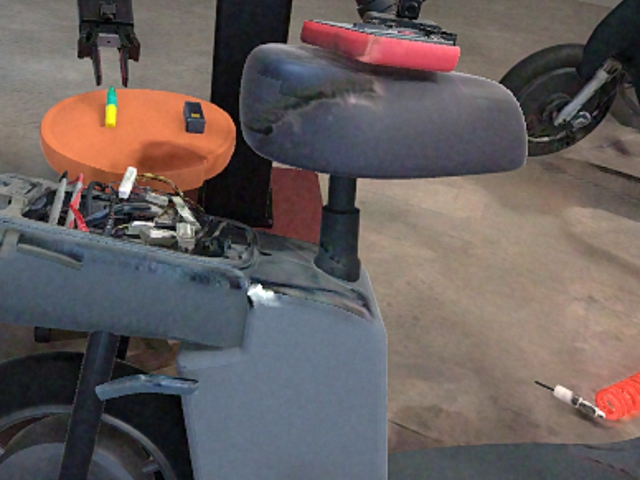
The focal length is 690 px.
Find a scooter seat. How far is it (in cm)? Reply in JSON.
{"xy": [370, 136], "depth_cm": 57.1}
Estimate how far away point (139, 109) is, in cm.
114.9
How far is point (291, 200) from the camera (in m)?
1.823
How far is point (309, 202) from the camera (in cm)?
182.7
